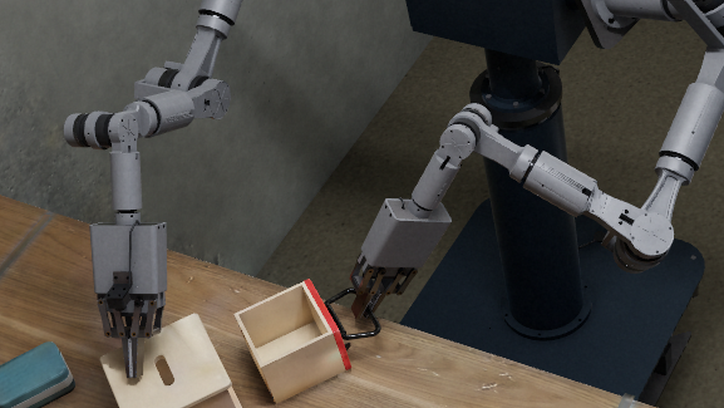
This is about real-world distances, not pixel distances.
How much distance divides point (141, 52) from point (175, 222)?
1.375 ft

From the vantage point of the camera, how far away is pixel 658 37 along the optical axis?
3.672 meters

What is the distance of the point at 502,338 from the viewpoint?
2750 millimetres

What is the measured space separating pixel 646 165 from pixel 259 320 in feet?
5.324

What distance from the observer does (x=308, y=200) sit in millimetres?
3472

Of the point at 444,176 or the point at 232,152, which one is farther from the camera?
the point at 232,152

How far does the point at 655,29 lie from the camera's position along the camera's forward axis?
145.47 inches

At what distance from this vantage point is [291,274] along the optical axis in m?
3.326

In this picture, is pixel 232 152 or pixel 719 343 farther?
pixel 232 152

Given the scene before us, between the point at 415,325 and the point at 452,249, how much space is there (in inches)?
8.55

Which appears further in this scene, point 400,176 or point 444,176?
point 400,176

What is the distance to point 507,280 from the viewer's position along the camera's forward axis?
2681 millimetres

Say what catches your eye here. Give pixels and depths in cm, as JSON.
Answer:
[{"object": "light wooden box", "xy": [192, 397], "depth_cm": 185.9}, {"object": "small teal case", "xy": [40, 368], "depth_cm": 203.3}, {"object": "wooden drawer", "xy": [303, 357], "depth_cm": 192.1}]

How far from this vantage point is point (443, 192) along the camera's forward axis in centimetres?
186.2

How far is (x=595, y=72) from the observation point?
3.622m

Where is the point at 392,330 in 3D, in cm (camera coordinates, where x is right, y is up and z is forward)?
(4.5, -18.8, 201.5)

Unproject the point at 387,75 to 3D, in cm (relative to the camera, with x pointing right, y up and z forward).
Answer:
(6.8, 34.4, 367.2)

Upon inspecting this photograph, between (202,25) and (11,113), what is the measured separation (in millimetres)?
544
